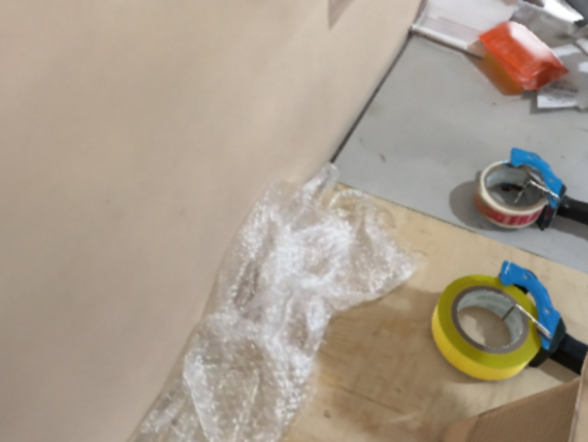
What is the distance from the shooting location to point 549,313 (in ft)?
1.998

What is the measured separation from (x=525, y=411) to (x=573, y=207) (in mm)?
418

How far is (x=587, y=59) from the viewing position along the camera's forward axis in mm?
971

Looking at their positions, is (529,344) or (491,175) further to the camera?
(491,175)

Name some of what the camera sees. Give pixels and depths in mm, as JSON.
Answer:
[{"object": "white packet", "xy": [460, 20], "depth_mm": 1030}, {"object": "blue tape dispenser", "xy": [550, 337], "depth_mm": 592}, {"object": "clear bubble wrap sheet", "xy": [249, 352], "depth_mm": 624}, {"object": "orange packet", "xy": [542, 66], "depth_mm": 911}]

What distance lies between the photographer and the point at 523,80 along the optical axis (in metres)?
0.909

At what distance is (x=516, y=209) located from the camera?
0.714m

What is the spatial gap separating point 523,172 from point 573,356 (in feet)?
0.944

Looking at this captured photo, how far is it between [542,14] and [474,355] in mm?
778

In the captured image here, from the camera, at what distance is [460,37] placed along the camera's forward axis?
3.390ft

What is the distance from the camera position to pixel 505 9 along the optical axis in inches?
38.73

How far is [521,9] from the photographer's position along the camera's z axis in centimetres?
100.6

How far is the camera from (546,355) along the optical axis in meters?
0.596

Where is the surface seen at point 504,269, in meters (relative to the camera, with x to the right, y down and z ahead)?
(0.276, 0.061, 0.647)

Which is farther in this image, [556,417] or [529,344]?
[529,344]

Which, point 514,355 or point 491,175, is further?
point 491,175

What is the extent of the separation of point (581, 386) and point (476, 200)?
49.2 cm

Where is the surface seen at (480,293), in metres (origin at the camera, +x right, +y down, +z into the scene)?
(0.244, 0.092, 0.645)
